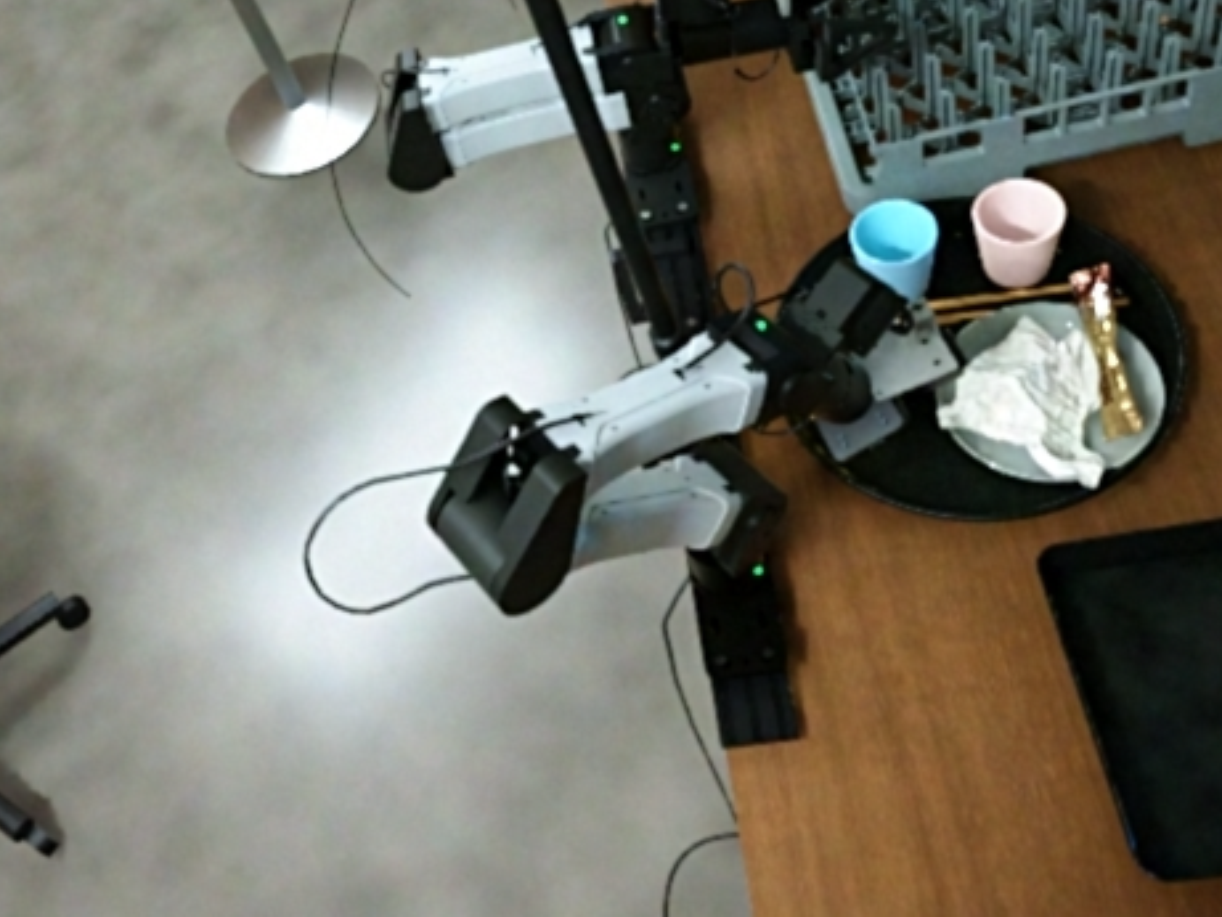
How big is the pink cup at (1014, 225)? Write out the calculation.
Real span: about 10.0 cm
Edges: (996, 282), (1030, 180)
Span in the image = sqrt((1030 - 996)^2 + (282 - 180)^2) = 108 px
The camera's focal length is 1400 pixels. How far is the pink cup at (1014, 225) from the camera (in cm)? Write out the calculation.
Depth = focal length * real span / span in the image = 1400 * 10.0 / 108 = 129.6 cm
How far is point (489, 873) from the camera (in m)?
1.890
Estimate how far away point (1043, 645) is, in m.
1.143
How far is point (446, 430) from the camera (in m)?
2.343
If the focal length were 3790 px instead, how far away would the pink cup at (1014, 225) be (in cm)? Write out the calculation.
Depth = focal length * real span / span in the image = 3790 * 10.0 / 108 = 350.9 cm
